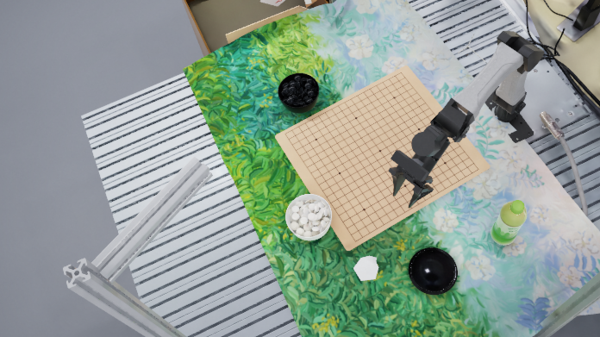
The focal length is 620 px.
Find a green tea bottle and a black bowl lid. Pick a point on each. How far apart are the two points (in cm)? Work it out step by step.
Green tea bottle: at (504, 236), depth ≈ 163.7 cm
Black bowl lid: at (439, 277), depth ≈ 166.6 cm
Offset in the image plane ≈ 20.2 cm
Depth offset = 166.6 − 163.7 = 2.9 cm
Straight-line distance = √(offset in the image plane² + depth offset²) = √(20.2² + 2.9²) = 20.4 cm
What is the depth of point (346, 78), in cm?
200.4
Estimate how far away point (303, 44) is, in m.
2.083
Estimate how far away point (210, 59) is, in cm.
207.1
